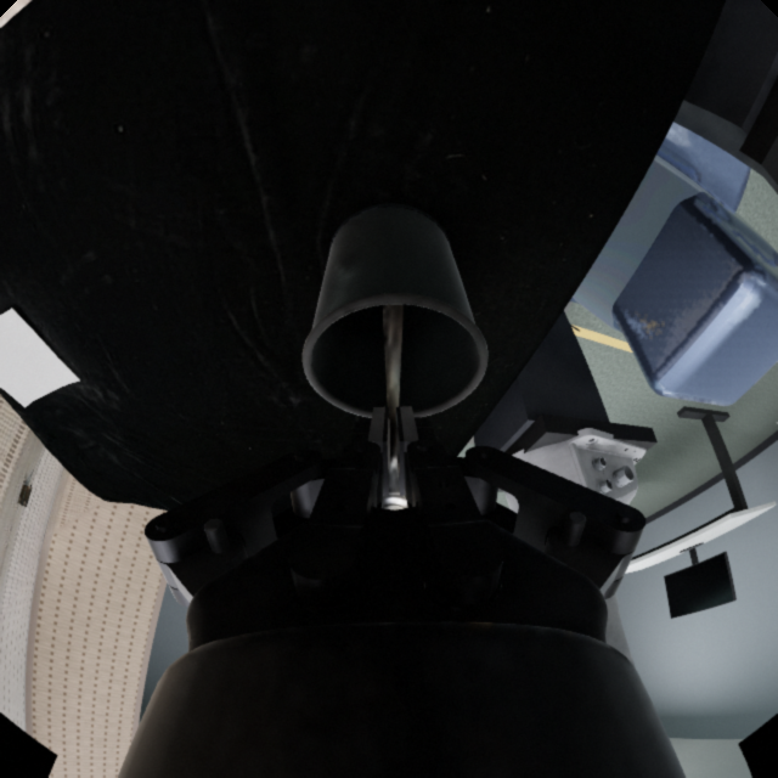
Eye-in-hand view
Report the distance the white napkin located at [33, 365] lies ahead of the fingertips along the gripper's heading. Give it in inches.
5.7in in the pointing direction.
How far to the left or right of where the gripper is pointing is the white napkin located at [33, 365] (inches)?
It comes to 16.6in left.
